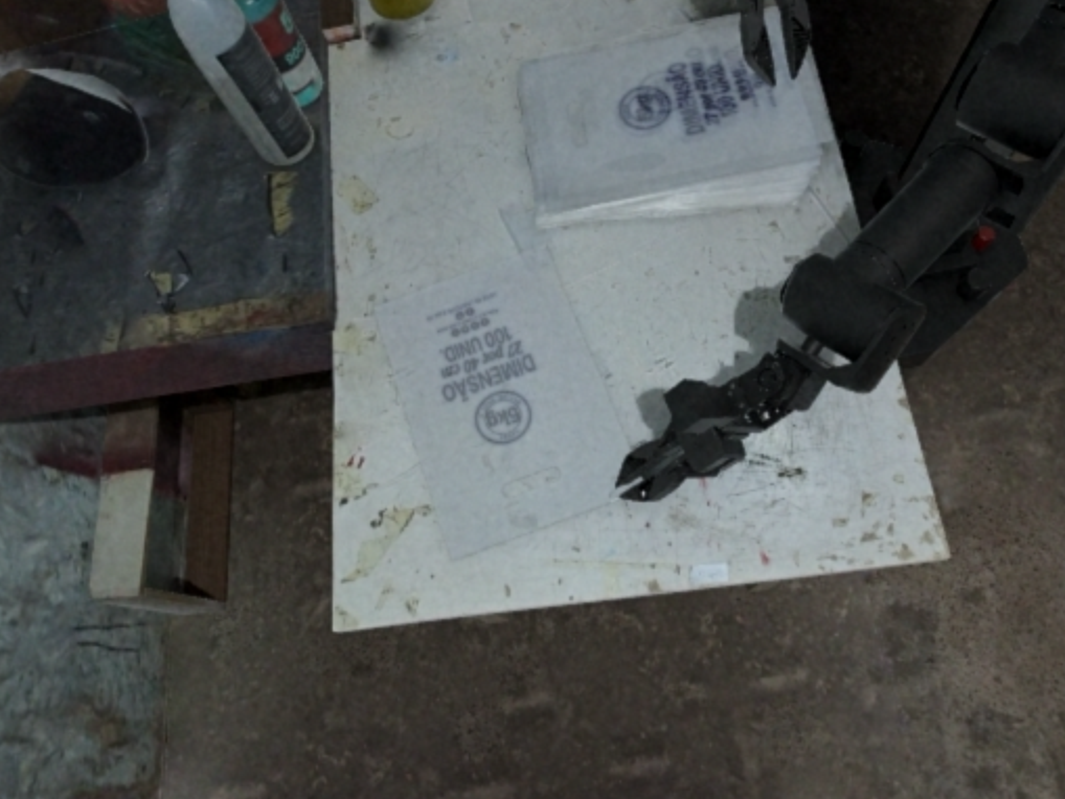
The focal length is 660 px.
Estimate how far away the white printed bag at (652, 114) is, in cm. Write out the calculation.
Real size ≈ 40.7 cm
Opposite edges: (535, 138), (801, 85)
Apparent size = √((801 - 535)² + (138 - 85)²) = 271 px
Distance from the camera = focal length × real size / apparent size = 660 × 40.7 / 271 = 99.1 cm
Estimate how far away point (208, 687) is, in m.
1.58
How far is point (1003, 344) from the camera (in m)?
1.70
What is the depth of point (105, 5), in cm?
110.8
